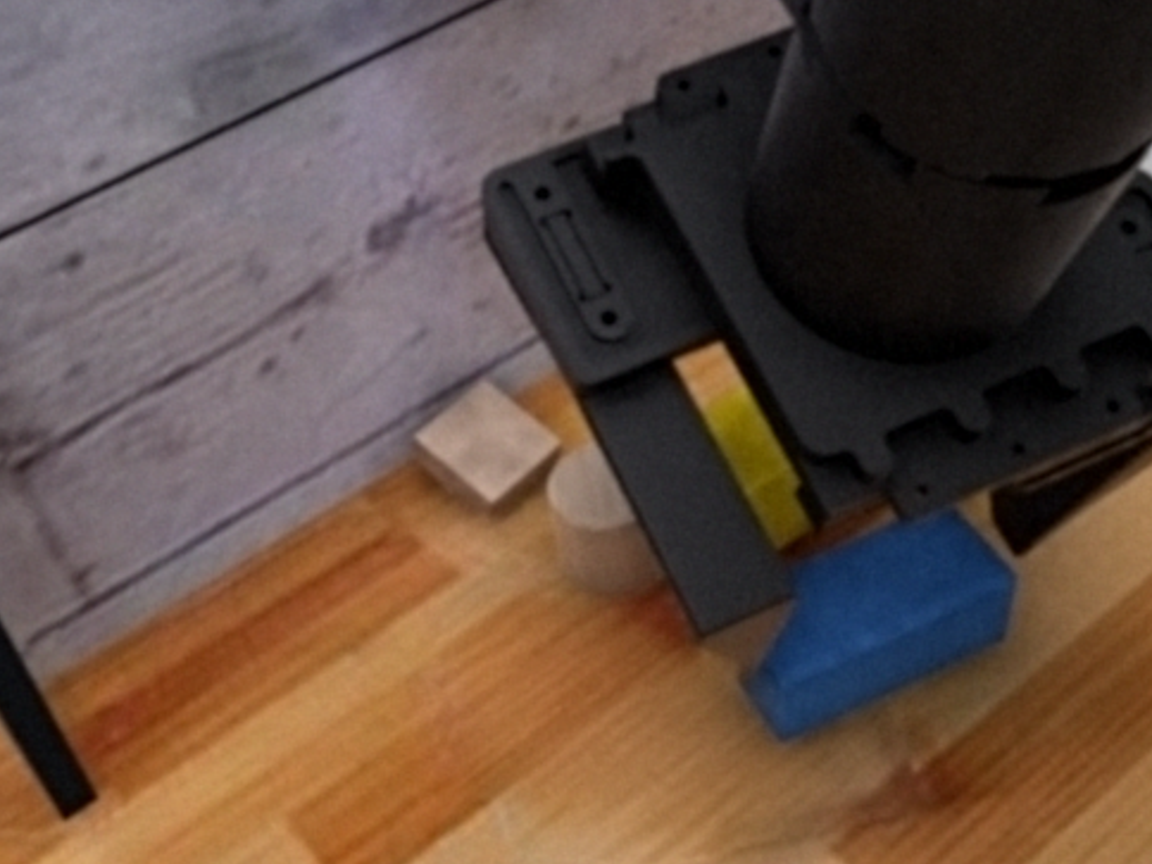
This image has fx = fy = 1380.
- How wide do my fingers need to spread to hold the beige block seen at (493, 448)?
- Probably around 1.3 inches.
